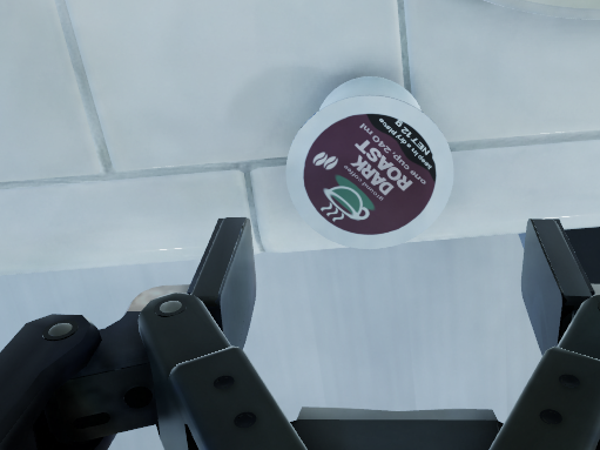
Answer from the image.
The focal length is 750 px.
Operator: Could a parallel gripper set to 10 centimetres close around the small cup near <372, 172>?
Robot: yes
